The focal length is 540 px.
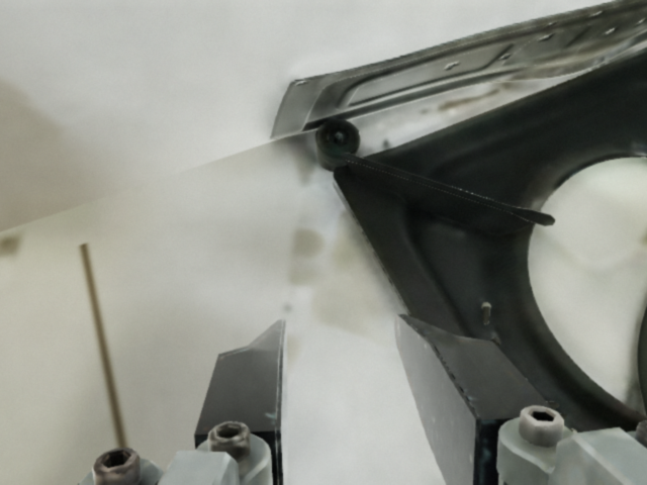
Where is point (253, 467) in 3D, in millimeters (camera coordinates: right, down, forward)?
(-8, 27, 64)

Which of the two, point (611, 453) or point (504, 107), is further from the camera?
point (504, 107)

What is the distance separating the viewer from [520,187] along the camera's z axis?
0.824 feet

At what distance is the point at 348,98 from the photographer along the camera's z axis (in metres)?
0.220

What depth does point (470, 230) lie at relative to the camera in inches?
9.48

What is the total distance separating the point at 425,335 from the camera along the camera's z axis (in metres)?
0.108

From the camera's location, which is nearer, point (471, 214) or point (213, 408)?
point (213, 408)

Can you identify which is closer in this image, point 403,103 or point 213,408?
point 213,408

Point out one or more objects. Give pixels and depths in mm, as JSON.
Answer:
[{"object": "grey metal sheet", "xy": [579, 50], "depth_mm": 258}, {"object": "small black knob", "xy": [344, 131], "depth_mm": 240}]

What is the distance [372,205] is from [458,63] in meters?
0.070

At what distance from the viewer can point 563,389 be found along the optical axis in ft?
0.691

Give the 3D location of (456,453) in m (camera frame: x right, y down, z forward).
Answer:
(0.021, 0.034, 0.086)

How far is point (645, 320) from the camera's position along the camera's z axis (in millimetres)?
225

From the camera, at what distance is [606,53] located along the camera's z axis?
27.8cm

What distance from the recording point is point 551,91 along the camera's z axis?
267mm

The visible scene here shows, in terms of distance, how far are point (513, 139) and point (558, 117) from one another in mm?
27

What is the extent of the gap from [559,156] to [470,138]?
46mm

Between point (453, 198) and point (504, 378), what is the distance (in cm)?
14.7
